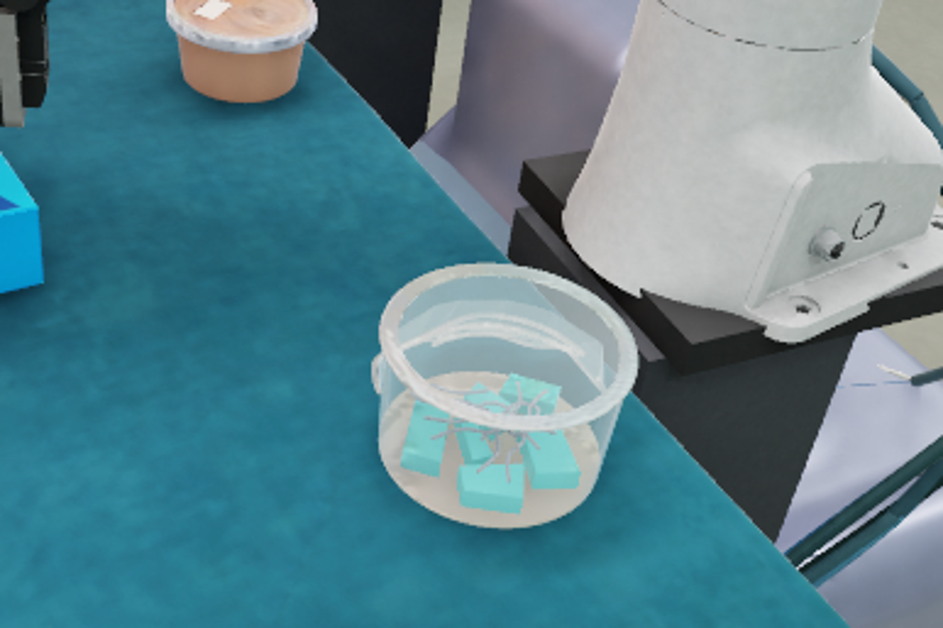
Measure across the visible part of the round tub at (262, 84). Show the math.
Real size ≈ 6.9 cm
Opposite edges: (181, 65), (297, 74)
Size in pixels = √((297 - 181)² + (74 - 65)²) = 116 px
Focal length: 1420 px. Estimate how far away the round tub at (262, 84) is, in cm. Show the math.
Depth = focal length · real size / size in pixels = 1420 · 6.9 / 116 = 84.5 cm
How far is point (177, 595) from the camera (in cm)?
55.1
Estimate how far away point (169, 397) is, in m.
0.637
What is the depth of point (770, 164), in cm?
66.4
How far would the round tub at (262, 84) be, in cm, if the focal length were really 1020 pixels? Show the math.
Depth = focal length · real size / size in pixels = 1020 · 6.9 / 116 = 60.7 cm
